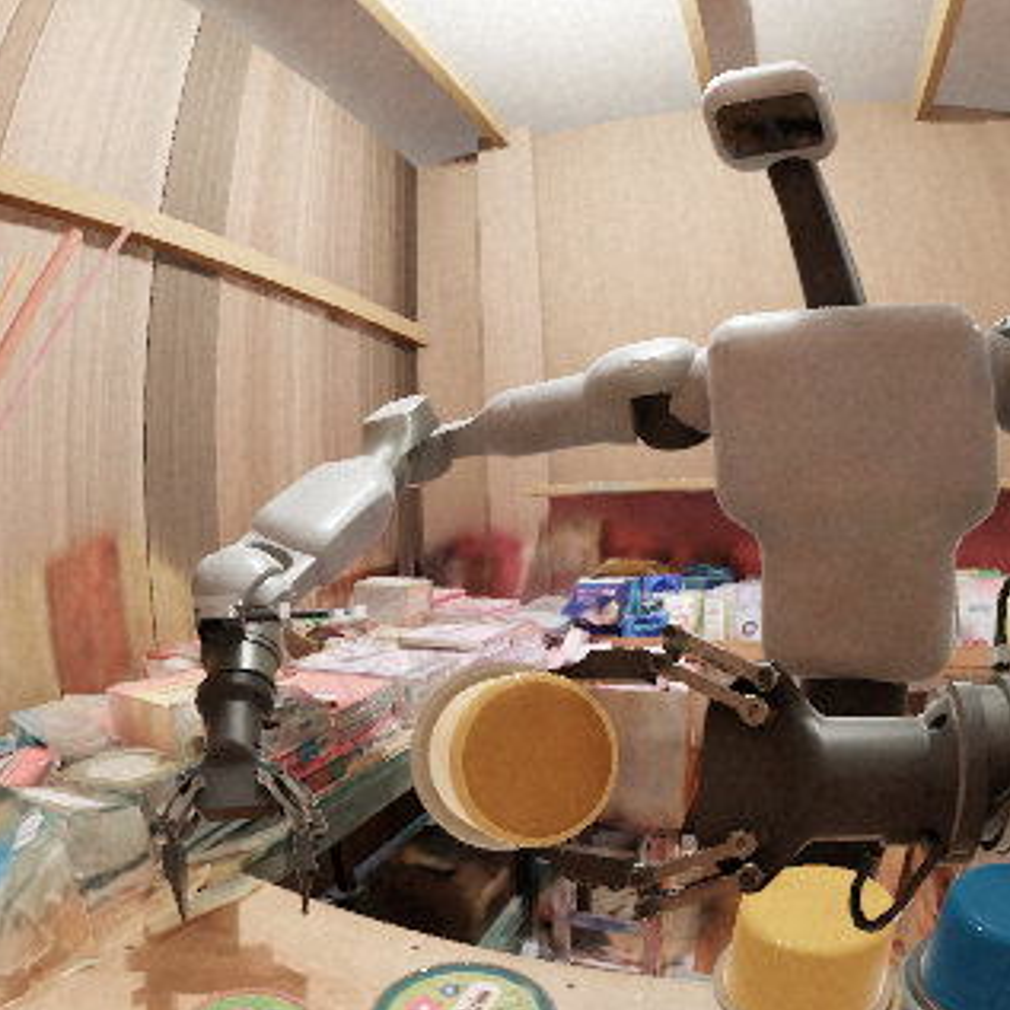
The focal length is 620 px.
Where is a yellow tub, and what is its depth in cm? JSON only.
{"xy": [552, 766], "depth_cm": 26.0}
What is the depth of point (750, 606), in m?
1.472
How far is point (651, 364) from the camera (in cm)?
63.7
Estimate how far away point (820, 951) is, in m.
0.251
